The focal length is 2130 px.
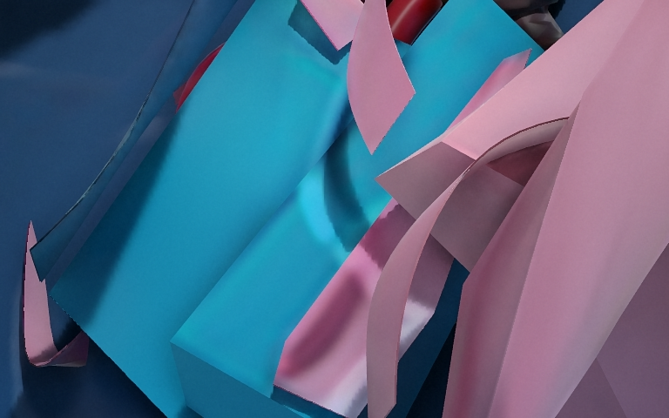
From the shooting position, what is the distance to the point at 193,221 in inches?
18.91

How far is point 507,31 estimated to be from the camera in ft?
1.62

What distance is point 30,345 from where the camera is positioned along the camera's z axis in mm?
482

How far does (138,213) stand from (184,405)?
0.146 ft

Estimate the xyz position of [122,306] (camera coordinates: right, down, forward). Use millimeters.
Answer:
(-47, 22, 471)

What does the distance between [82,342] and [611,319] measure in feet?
0.55

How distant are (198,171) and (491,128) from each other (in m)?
0.08

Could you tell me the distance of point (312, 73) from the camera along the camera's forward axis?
499 millimetres

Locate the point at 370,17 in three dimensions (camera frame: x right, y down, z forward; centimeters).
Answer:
(0.8, -4.1, 45.3)

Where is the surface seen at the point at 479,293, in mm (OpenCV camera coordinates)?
(28, 16, 412)

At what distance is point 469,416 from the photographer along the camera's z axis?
1.304 ft

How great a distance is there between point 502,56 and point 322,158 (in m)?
0.05

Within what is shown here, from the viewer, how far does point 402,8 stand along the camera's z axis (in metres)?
0.52

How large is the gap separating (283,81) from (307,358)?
8.0cm

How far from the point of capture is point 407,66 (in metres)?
0.48

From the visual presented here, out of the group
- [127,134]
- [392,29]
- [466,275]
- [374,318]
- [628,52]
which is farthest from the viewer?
[392,29]

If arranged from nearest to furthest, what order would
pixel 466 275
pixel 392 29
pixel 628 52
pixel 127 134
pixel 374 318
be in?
pixel 628 52
pixel 374 318
pixel 127 134
pixel 466 275
pixel 392 29

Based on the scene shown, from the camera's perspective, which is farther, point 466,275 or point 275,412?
point 466,275

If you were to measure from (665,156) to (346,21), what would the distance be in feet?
0.53

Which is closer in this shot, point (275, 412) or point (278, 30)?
point (275, 412)

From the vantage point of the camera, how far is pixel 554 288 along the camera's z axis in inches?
14.50

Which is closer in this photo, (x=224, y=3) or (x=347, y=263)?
(x=347, y=263)

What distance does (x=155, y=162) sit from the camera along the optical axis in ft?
1.58
